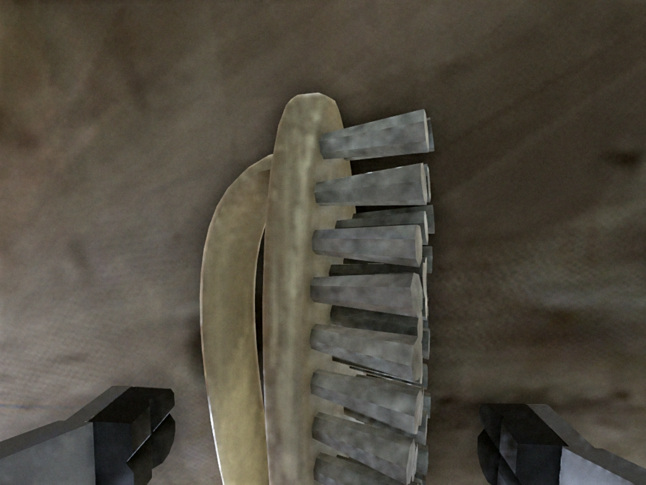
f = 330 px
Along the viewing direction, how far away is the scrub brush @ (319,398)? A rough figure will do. Approx. 6 centimeters
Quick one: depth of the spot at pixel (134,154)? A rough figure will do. Approx. 8 centimeters
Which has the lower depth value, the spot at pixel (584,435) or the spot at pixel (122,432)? The spot at pixel (122,432)
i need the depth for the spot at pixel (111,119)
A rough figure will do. Approx. 8 centimeters
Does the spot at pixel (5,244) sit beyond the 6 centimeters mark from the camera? Yes
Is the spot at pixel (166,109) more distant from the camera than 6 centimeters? Yes
